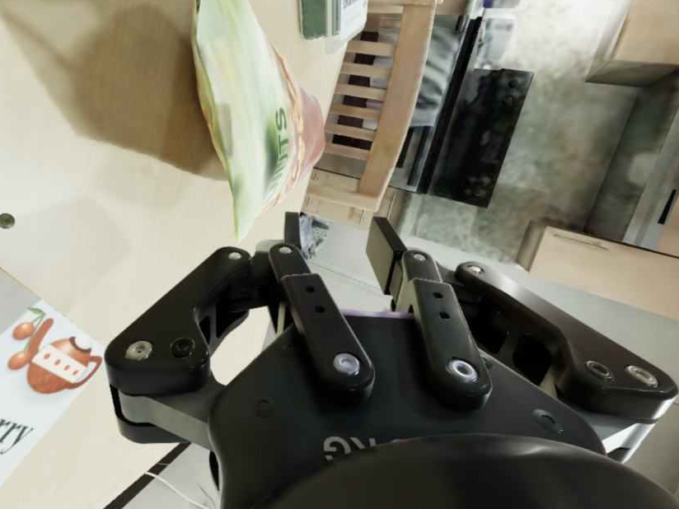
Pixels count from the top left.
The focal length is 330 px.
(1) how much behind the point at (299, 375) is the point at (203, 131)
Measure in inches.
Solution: ~8.7 in
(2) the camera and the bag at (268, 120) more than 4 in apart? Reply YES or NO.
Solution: YES
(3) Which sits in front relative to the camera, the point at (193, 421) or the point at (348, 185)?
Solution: the point at (193, 421)
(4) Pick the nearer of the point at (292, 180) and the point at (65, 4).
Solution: the point at (65, 4)
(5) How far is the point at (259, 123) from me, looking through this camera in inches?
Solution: ~7.5 in
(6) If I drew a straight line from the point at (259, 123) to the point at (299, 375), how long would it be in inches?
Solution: ~6.3 in
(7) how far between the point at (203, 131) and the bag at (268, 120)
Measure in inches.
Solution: ~5.3 in
